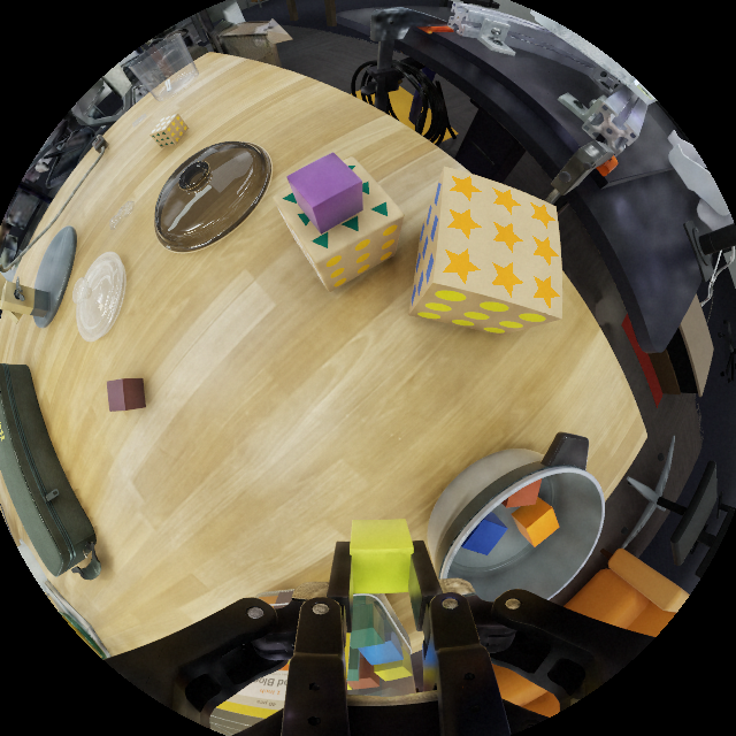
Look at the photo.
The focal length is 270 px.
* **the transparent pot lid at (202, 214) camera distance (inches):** 6
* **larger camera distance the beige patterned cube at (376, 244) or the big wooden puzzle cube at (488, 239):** beige patterned cube
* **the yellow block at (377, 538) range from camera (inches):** 4
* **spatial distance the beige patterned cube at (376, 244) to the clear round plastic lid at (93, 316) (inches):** 11
